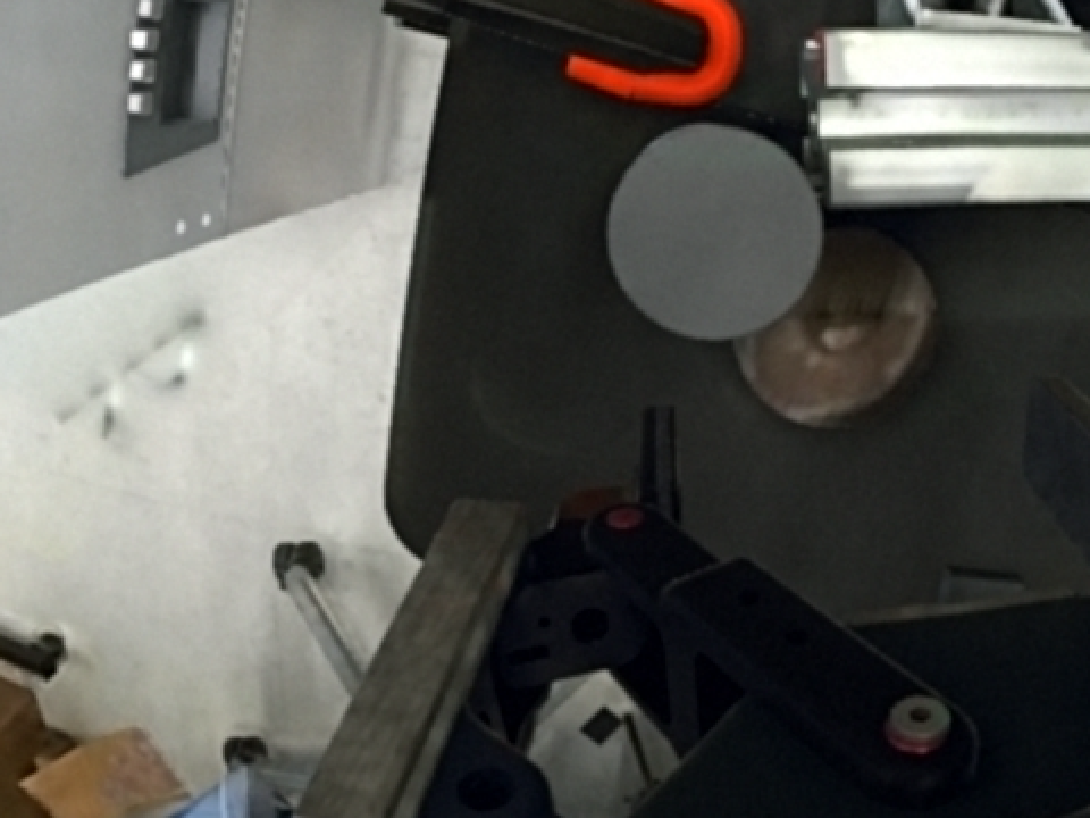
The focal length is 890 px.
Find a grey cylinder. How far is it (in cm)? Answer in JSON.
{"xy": [739, 226], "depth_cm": 18.0}
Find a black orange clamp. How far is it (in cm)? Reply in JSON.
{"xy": [648, 23], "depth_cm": 19.8}
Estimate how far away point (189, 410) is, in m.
1.01
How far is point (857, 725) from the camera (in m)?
0.07
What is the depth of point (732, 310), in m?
0.18
